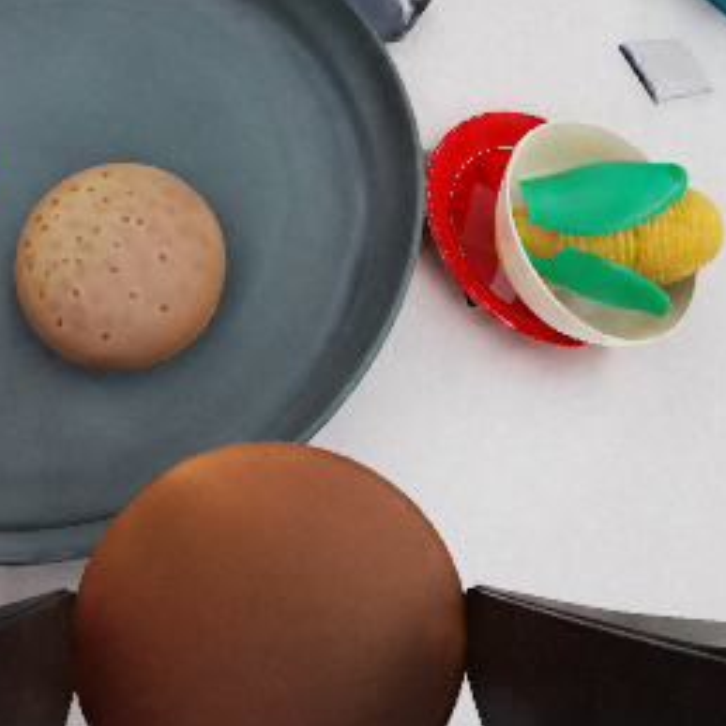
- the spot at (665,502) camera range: 23.9 cm.
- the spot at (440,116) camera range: 26.0 cm.
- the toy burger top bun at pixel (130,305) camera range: 18.0 cm.
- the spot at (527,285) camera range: 20.8 cm.
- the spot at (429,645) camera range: 10.7 cm.
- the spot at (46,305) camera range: 17.7 cm.
